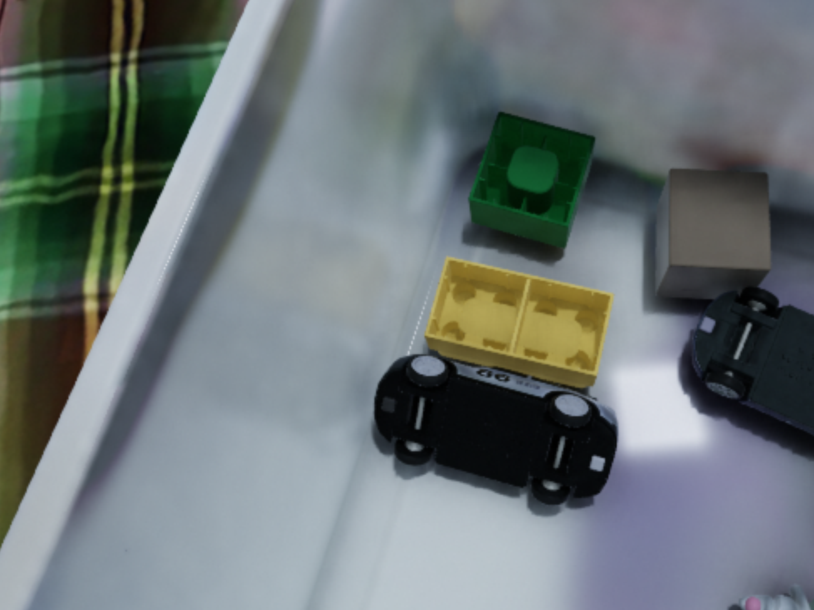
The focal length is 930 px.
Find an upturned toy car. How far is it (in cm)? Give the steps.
Location: (564, 448)
Edge pixels: (376, 393), (613, 461)
Apparent size = sqrt((613 - 376)^2 + (461 - 393)^2) = 247 px
Physical size: about 6.0 cm
Distance = focal length * physical size / apparent size = 930 * 6.0 / 247 = 22.6 cm
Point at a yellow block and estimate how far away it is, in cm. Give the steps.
Location: (570, 351)
Edge pixels: (433, 304), (604, 342)
Apparent size = sqrt((604 - 433)^2 + (342 - 304)^2) = 175 px
Physical size: about 4.6 cm
Distance = focal length * physical size / apparent size = 930 * 4.6 / 175 = 24.4 cm
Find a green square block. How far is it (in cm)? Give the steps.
Location: (537, 193)
Edge pixels: (514, 235), (546, 123)
Apparent size = sqrt((546 - 514)^2 + (235 - 123)^2) = 116 px
Physical size: about 3.1 cm
Distance = focal length * physical size / apparent size = 930 * 3.1 / 116 = 24.9 cm
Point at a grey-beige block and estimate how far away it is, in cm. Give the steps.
Location: (701, 219)
Edge pixels: (656, 233), (770, 233)
Apparent size = 770 - 656 = 114 px
Physical size: about 3.1 cm
Distance = focal length * physical size / apparent size = 930 * 3.1 / 114 = 25.3 cm
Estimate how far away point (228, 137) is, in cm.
13.8
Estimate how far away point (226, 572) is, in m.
0.176
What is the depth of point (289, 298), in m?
0.174
